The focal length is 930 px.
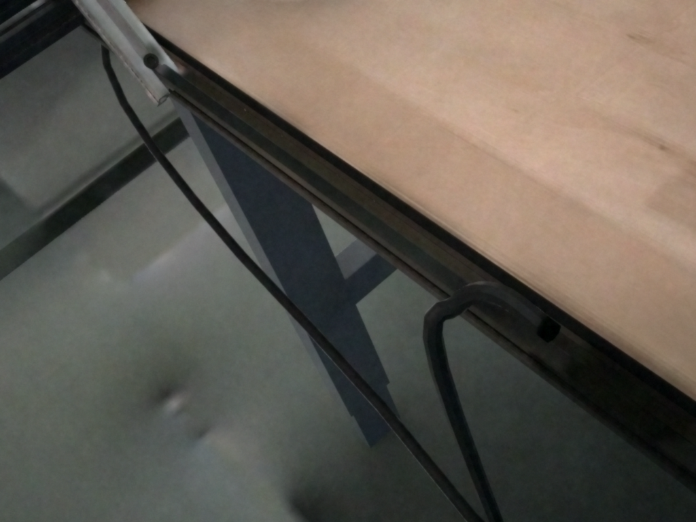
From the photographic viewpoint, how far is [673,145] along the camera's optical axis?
40.6cm

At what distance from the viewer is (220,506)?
1.31 meters

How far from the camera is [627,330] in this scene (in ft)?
1.17

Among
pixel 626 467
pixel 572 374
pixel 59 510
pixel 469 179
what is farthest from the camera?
pixel 59 510

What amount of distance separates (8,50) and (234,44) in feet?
0.47

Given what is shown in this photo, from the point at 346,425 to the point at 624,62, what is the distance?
3.153 feet

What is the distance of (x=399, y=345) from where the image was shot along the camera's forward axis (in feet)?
4.59

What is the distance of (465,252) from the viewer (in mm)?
387

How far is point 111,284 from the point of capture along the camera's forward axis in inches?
64.56

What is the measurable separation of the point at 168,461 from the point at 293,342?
10.21 inches

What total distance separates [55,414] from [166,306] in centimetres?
24.7

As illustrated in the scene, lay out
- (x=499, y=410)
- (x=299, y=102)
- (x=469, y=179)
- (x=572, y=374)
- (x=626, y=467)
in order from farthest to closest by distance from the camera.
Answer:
(x=499, y=410)
(x=626, y=467)
(x=299, y=102)
(x=469, y=179)
(x=572, y=374)

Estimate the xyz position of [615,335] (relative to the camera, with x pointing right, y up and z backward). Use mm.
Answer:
(102, -28, -356)

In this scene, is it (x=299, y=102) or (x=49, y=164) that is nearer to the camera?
(x=299, y=102)

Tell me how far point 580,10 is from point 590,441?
856mm

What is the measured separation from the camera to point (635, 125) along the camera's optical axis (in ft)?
1.38

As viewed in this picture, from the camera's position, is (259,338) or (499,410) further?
(259,338)

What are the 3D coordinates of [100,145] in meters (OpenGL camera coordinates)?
(-0.505, 0.235, -1.896)

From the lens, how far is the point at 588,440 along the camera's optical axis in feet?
4.03

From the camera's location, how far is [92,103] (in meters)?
1.99

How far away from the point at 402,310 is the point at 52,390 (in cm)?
59.1

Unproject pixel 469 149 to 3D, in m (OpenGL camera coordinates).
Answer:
(0.057, 0.053, -0.438)

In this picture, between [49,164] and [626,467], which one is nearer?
[626,467]
